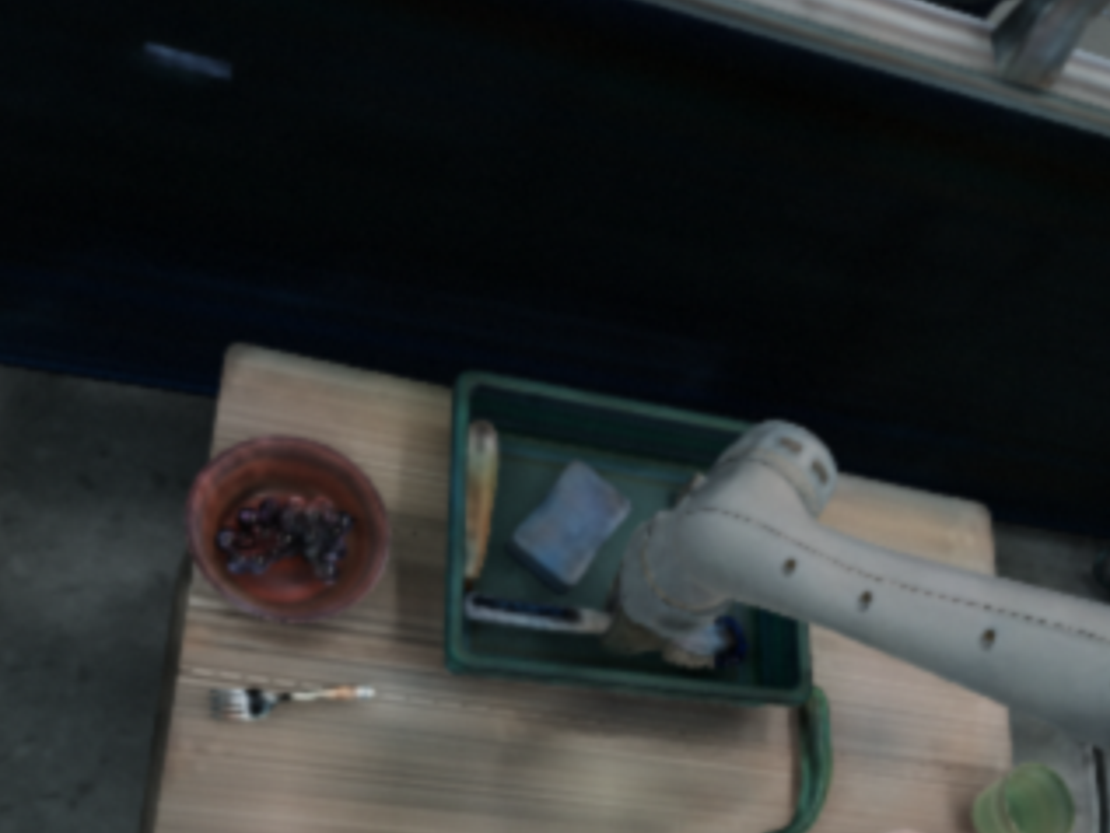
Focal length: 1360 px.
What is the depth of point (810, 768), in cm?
121.6
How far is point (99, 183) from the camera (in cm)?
126.2
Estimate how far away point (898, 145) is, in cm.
124.7
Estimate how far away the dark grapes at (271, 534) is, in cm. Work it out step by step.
Real size ≈ 10.0 cm
Edges: (218, 528), (345, 543)
Apparent size = √((345 − 218)² + (543 − 528)²) = 128 px
Depth = focal length × real size ÷ apparent size = 1360 × 10.0 ÷ 128 = 106.2 cm
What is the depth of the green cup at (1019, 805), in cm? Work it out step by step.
Real size ≈ 9.2 cm
Edges: (973, 805), (1074, 805)
Apparent size = 1074 − 973 = 101 px
Depth = focal length × real size ÷ apparent size = 1360 × 9.2 ÷ 101 = 123.9 cm
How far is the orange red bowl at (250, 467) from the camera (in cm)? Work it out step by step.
Real size ≈ 15.8 cm
Edges: (186, 528), (388, 528)
Apparent size = 388 − 186 = 202 px
Depth = focal length × real size ÷ apparent size = 1360 × 15.8 ÷ 202 = 106.4 cm
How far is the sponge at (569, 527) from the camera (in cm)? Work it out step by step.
Real size ≈ 6.7 cm
Edges: (539, 503), (598, 551)
Apparent size = √((598 − 539)² + (551 − 503)²) = 76 px
Depth = focal length × real size ÷ apparent size = 1360 × 6.7 ÷ 76 = 119.9 cm
